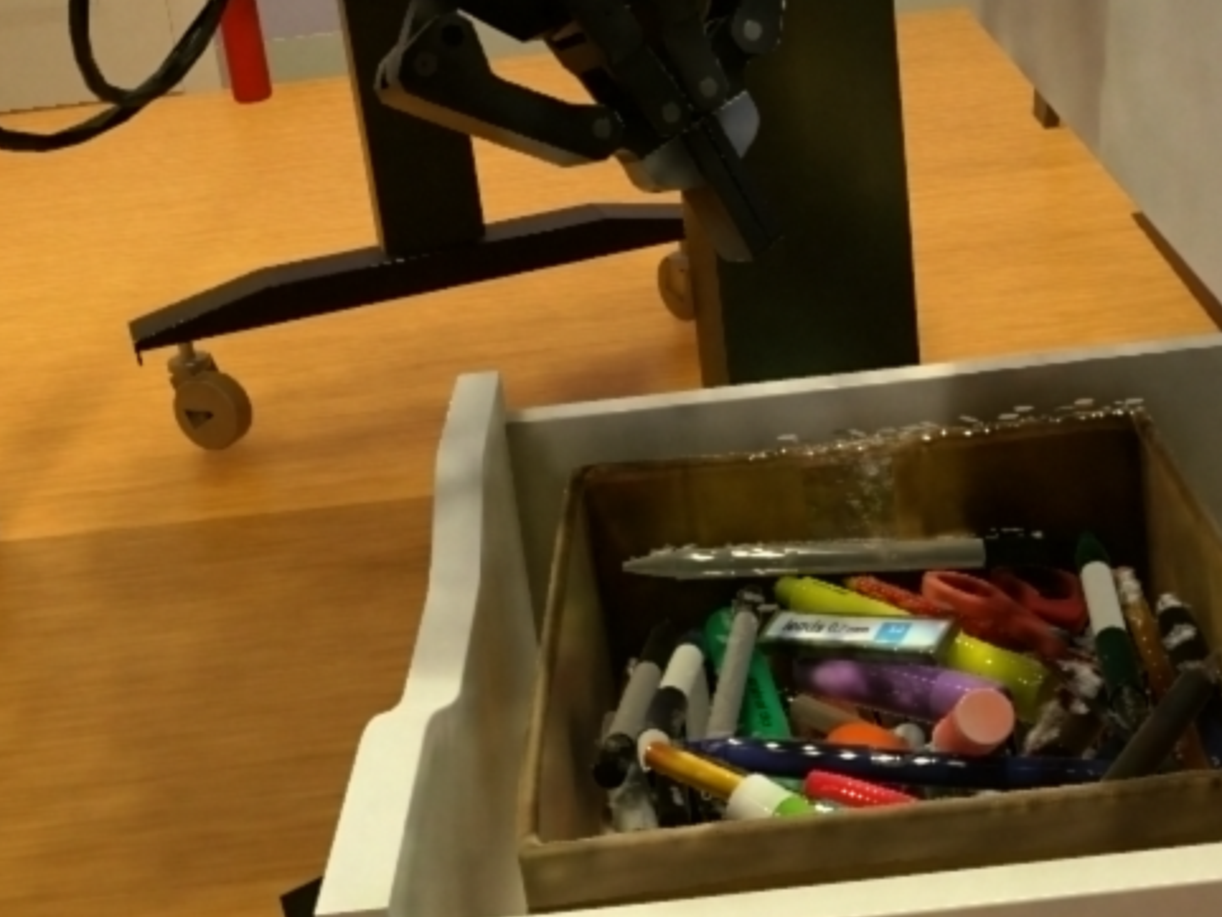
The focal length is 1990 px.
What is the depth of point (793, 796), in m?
0.525
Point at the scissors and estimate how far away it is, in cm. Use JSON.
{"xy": [1017, 603], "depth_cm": 66.4}
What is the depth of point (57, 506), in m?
1.877
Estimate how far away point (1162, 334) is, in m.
1.985
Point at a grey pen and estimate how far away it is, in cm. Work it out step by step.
Location: (839, 557)
Opposite edges: (625, 563), (1048, 549)
Apparent size = √((1048 − 625)² + (563 − 549)²) = 423 px
True size ≈ 14.5 cm
Distance = focal length × true size / apparent size = 1990 × 14.5 / 423 = 68.2 cm
